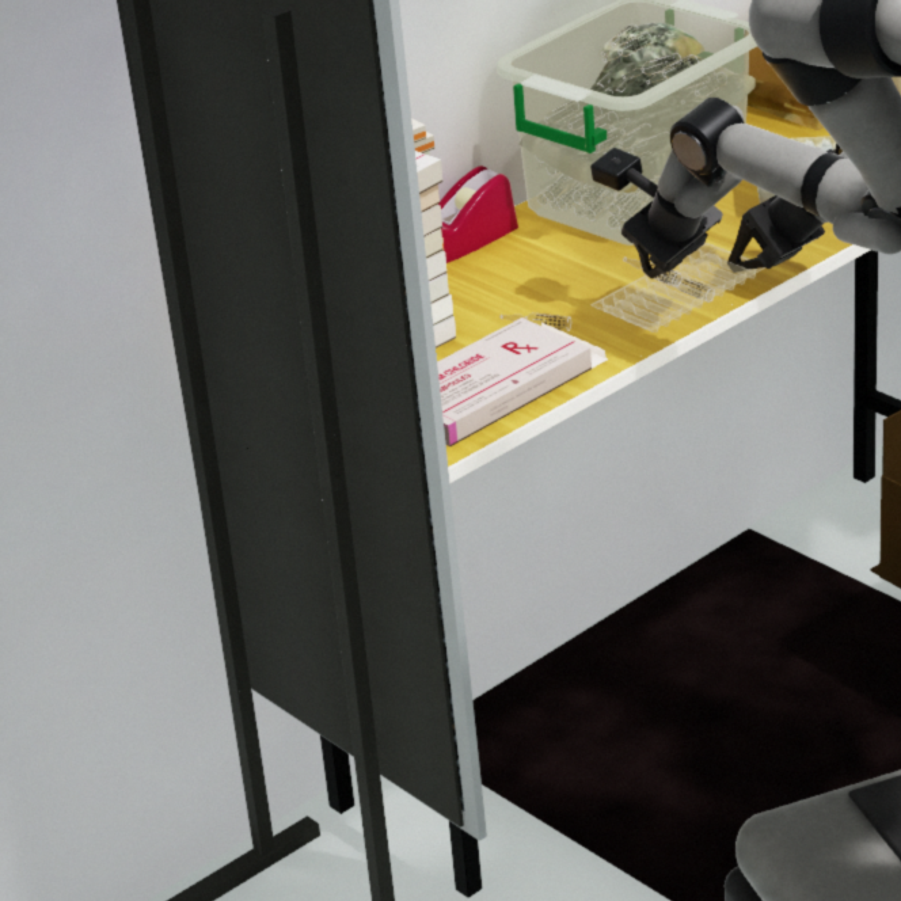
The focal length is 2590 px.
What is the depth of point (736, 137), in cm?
265.9
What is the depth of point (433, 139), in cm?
294.0
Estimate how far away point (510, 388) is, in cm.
276.3
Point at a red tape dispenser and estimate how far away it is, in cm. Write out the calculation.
Location: (478, 208)
Edge pixels: (457, 180), (489, 244)
Span in pixels = sqrt((489 - 457)^2 + (244 - 180)^2) = 72 px
True span: about 8.6 cm
Distance = focal length * true span / span in pixels = 2590 * 8.6 / 72 = 309.4 cm
